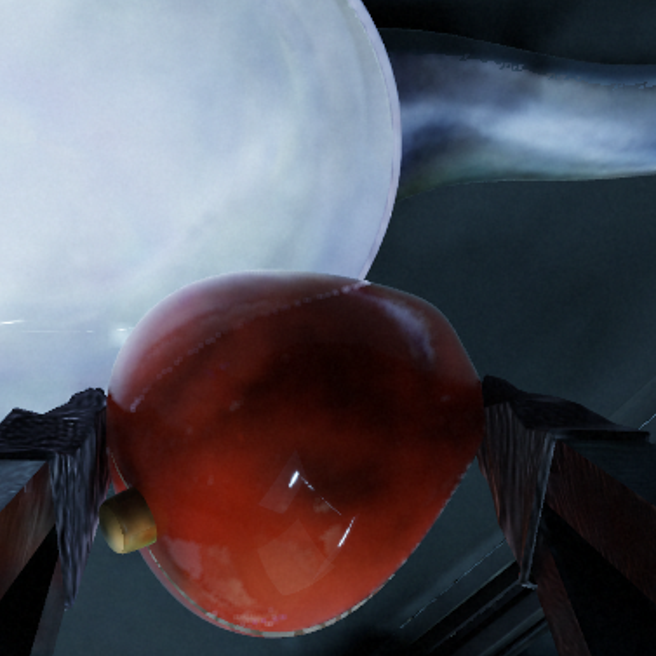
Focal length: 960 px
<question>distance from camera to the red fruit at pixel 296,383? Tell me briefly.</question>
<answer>About 11.9 cm.</answer>
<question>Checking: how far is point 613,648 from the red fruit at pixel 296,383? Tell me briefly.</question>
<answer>Close to 4.8 cm.</answer>
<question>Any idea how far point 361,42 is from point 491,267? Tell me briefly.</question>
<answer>About 10.0 cm.</answer>
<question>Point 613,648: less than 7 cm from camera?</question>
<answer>No</answer>
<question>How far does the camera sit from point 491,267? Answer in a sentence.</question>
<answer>Its depth is about 24.3 cm.</answer>
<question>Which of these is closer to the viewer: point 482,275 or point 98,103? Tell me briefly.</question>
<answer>Going with point 98,103.</answer>
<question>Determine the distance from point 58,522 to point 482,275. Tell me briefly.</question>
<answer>roughly 14.9 cm</answer>
